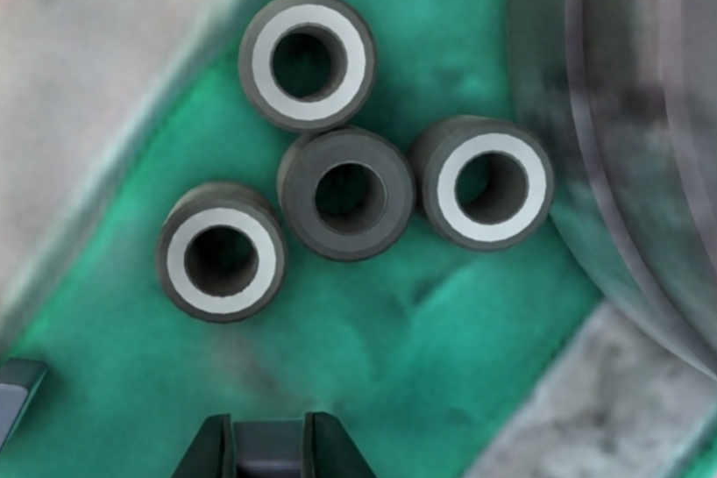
Relative to where the jaws point in the wrist view, the roller weight at x=357, y=60 is 4.7 cm up.
The roller weight at x=357, y=60 lies to the gripper's right.
The gripper's remaining advance to be level with the roller weight at x=357, y=60 is 2.4 cm.
